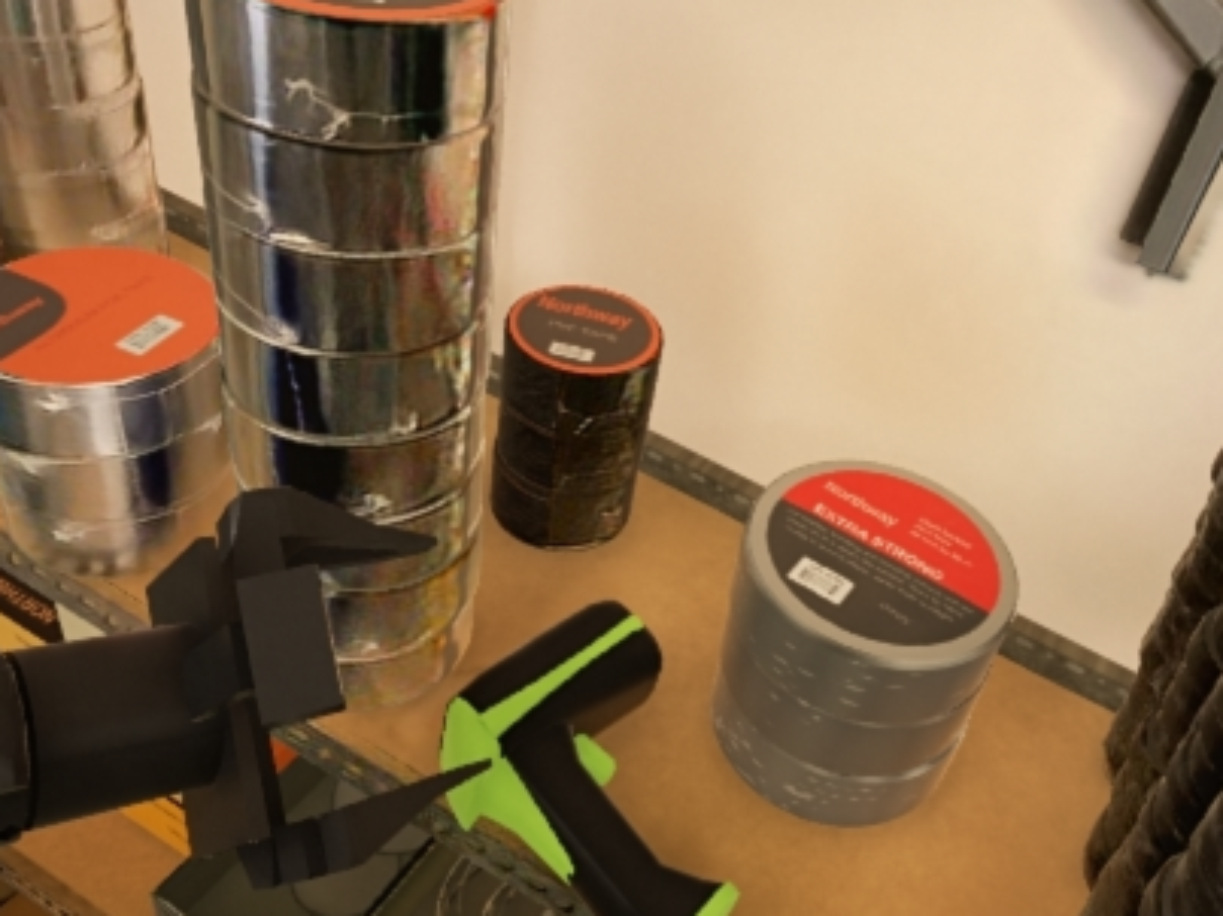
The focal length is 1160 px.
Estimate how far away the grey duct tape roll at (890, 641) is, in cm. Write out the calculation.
Physical size ~ 14.3 cm
Edge pixels: (744, 528), (995, 654)
Apparent size = sqrt((995 - 744)**2 + (654 - 528)**2) = 281 px
Distance from the camera = focal length * physical size / apparent size = 1160 * 14.3 / 281 = 59.0 cm
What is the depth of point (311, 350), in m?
0.50
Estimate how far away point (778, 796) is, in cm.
65.3
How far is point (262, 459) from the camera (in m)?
0.55
